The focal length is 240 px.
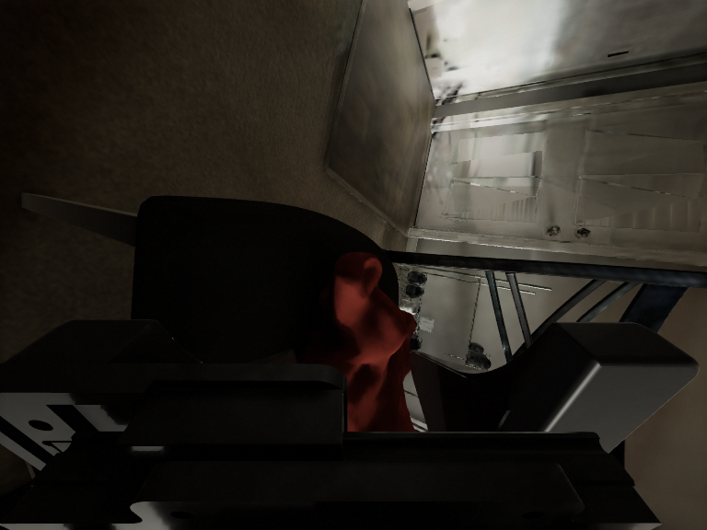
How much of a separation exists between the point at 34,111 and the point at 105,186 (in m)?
0.12

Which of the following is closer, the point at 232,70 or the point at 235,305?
the point at 235,305

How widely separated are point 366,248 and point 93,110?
0.53 metres

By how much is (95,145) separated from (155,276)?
19.34 inches

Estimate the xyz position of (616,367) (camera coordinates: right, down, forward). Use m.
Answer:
(0.046, 0.018, 0.042)

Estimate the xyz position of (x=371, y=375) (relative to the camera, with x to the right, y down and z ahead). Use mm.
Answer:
(17, 102, 222)

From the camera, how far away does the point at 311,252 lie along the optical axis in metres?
0.24

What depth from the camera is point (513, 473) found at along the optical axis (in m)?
0.03

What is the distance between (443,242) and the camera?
194.0 cm

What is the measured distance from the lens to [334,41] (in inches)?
35.56

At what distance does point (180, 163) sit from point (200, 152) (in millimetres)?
54

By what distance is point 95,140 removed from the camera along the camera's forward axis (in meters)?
0.42

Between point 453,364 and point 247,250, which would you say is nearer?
point 453,364

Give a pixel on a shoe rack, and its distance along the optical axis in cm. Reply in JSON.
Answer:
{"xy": [400, 264], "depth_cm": 155.3}

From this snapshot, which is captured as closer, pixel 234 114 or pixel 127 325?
pixel 127 325

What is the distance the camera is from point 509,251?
1719 millimetres

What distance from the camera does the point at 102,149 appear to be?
0.43 meters

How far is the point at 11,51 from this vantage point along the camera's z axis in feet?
1.11
